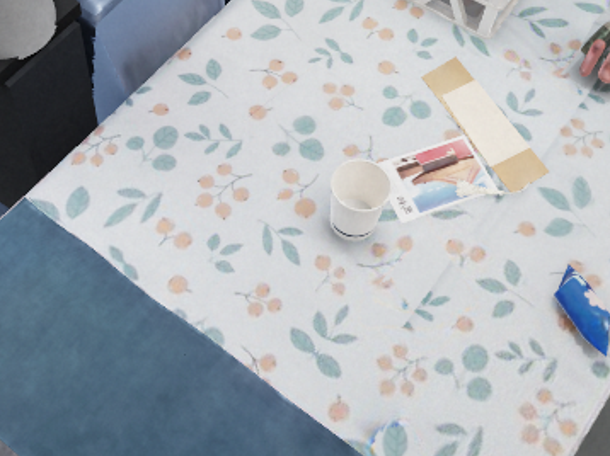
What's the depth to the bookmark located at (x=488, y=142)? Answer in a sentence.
The depth of the bookmark located at (x=488, y=142) is 127 cm.

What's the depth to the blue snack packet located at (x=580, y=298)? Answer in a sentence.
The depth of the blue snack packet located at (x=580, y=298) is 112 cm.

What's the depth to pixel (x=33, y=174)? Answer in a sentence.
The depth of pixel (x=33, y=174) is 145 cm.

